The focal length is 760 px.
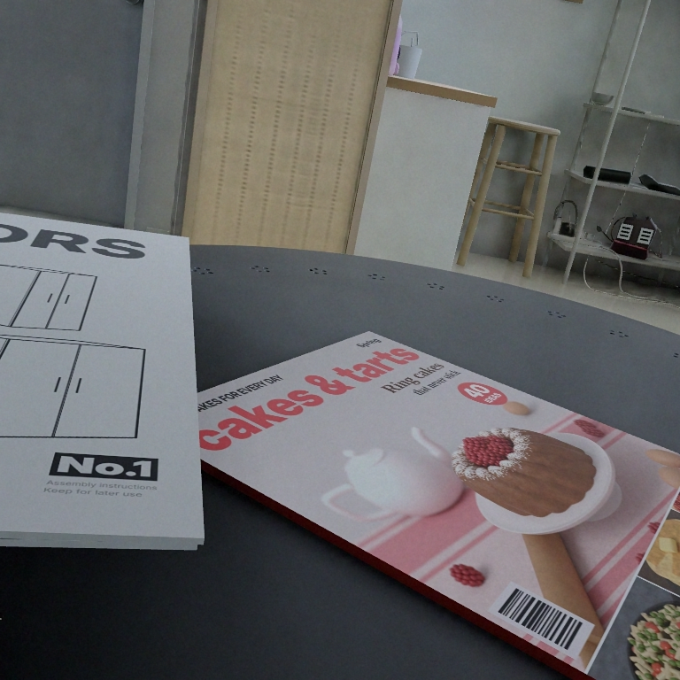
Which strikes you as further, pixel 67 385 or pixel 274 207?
pixel 274 207

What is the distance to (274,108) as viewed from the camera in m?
1.988

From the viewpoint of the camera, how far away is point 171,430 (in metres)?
0.243

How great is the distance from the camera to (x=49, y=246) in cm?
39.6

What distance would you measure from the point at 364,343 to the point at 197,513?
0.982 feet

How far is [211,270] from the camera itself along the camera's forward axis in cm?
60.1

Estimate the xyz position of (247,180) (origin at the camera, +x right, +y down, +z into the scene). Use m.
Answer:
(-0.248, -0.428, 2.041)

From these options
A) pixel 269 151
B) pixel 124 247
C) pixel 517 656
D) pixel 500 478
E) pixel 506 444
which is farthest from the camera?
pixel 269 151

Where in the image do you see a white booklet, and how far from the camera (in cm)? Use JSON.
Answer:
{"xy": [4, 542], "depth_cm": 18.4}

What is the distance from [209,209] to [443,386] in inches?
66.46

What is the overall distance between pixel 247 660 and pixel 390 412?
19.1cm

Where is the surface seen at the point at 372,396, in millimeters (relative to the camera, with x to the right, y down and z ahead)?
(18, 31, 419)

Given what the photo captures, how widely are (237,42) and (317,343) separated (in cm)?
161.3

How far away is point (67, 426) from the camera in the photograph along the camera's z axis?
0.233 meters

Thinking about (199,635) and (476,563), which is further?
(476,563)

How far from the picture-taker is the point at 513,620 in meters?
0.264

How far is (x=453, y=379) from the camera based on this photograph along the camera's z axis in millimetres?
465

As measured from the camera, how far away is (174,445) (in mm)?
234
